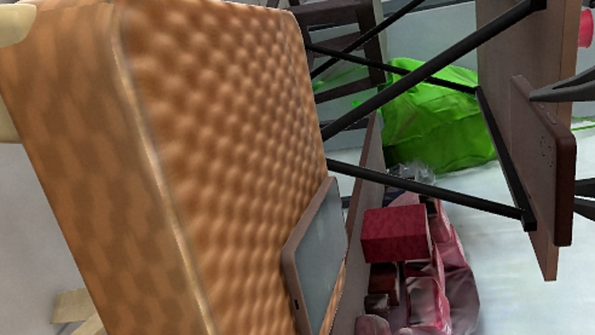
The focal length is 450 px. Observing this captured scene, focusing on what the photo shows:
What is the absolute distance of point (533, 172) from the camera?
0.309m

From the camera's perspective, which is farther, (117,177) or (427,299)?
(427,299)

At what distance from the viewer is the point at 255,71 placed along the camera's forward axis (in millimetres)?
305

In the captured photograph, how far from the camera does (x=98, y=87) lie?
17.7 cm

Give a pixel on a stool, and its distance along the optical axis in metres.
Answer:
(109,116), 0.179 metres

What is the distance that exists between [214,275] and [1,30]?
0.401 ft

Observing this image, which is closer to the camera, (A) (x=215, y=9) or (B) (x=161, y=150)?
(B) (x=161, y=150)

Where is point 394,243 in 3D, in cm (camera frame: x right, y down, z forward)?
(19.8, 15.7, 86.8)

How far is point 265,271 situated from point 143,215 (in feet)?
0.346

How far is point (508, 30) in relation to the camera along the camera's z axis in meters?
0.737

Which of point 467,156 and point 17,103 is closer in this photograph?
point 17,103

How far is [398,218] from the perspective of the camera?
2.984 ft

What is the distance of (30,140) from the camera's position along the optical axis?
0.616ft

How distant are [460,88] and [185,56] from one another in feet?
3.524

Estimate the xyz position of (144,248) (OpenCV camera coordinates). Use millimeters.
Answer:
(-63, 36, 192)

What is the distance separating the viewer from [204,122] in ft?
0.756

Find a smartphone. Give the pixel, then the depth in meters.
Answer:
(316, 253), 0.342 meters

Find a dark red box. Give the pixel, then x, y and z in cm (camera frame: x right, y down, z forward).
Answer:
(386, 226), at (18.6, 12.6, 89.4)

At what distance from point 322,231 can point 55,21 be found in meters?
0.240

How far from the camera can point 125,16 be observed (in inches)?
7.18
